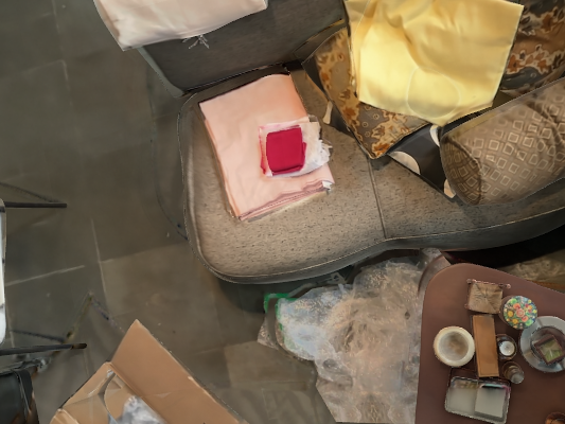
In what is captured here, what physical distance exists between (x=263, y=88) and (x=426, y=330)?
2.940ft

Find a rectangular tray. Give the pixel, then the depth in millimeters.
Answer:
(491, 400), 1834 millimeters

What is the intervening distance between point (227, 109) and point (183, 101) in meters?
0.295

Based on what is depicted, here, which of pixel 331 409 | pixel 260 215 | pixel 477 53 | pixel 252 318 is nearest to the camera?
pixel 477 53

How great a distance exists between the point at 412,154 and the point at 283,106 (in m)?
0.437

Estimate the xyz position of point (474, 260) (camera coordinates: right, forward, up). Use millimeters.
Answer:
(689, 2292, -173)

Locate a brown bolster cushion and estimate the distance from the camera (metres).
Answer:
(527,136), 1.652 metres

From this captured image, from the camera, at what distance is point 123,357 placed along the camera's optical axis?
2.149 meters

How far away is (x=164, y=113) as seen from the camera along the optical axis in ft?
8.501

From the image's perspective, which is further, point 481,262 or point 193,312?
point 193,312

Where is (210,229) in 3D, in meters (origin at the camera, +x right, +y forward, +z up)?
(-0.228, 2.025, -0.055)

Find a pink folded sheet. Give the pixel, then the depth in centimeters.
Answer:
(263, 111), 199.8 centimeters

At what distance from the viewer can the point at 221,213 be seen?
201.6cm

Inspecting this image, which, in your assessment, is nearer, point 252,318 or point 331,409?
point 331,409

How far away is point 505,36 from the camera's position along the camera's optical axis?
164.8 centimetres

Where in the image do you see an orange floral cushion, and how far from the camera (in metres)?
[339,66], 1.795 metres

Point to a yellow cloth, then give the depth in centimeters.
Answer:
(448,40), 169.0 centimeters

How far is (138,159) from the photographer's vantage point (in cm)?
259.5

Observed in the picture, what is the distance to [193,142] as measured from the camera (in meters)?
2.105

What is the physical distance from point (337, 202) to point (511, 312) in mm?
581

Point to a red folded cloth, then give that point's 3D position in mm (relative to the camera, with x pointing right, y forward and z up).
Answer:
(290, 144), at (26, 1947, 205)

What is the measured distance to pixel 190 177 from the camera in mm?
2109

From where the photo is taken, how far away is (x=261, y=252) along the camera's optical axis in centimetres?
198.9
